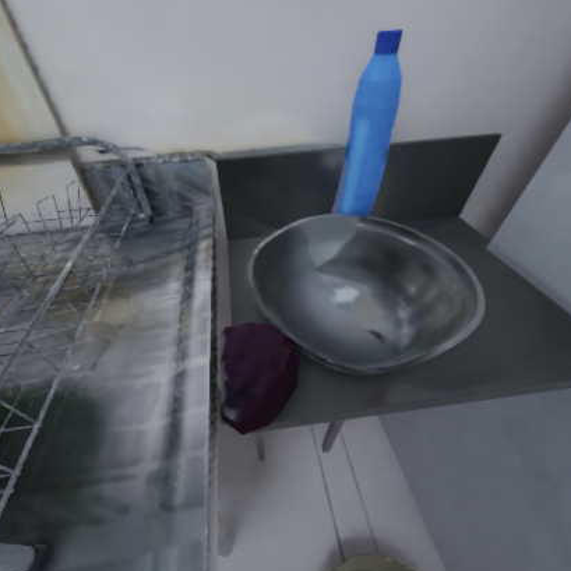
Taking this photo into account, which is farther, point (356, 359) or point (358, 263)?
point (358, 263)

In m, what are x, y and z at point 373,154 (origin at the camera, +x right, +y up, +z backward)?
(0.114, 0.186, -0.406)

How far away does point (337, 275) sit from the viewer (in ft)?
1.563

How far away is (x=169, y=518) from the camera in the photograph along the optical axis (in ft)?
0.578

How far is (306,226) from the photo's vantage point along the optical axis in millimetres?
457

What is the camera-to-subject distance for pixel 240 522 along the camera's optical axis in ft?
2.791

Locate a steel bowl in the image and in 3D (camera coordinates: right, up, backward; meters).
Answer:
(324, 299), at (0.050, -0.023, -0.441)

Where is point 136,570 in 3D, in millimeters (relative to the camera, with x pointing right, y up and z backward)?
(-100, -184, -161)

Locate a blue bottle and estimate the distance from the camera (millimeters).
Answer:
[362,145], 402 millimeters

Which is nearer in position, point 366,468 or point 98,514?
point 98,514

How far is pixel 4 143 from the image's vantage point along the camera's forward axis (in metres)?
0.347

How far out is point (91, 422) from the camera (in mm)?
220

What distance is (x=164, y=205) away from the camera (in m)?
0.477

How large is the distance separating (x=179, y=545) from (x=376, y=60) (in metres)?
0.513

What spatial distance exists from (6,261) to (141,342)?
1.023ft

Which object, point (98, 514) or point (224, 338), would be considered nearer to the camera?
point (98, 514)

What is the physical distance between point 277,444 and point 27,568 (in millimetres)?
985

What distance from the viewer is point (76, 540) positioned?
0.545 ft

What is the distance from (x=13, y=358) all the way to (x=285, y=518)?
3.344ft
